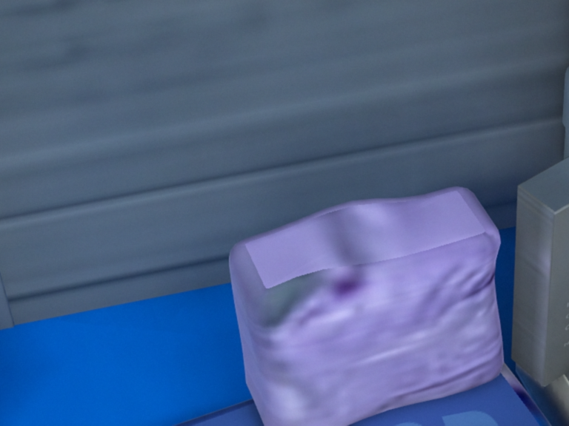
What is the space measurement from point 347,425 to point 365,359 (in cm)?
7.0

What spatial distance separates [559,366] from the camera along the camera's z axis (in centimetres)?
118.9

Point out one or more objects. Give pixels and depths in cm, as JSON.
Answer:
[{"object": "purple bag", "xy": [379, 290], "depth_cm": 109.4}]

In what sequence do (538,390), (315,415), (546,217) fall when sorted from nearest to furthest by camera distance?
1. (546,217)
2. (315,415)
3. (538,390)

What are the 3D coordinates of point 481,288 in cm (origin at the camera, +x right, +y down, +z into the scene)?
(14.6, 5.6, 113.1)

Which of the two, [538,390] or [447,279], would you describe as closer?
[447,279]

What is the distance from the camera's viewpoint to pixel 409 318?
3.664ft

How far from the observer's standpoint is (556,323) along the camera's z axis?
1151 millimetres

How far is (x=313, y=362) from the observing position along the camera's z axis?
111.5 centimetres

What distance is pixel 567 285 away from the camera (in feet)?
3.711

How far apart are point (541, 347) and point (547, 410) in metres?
0.113

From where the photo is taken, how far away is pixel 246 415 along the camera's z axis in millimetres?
1206

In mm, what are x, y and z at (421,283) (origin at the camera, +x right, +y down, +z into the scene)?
(99, 51, 1102)

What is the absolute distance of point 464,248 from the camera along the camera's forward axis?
1.106 meters

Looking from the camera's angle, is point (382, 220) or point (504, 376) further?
point (504, 376)

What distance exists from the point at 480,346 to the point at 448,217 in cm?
10.9

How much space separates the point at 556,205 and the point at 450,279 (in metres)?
0.096

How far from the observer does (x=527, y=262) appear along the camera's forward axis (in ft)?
3.707
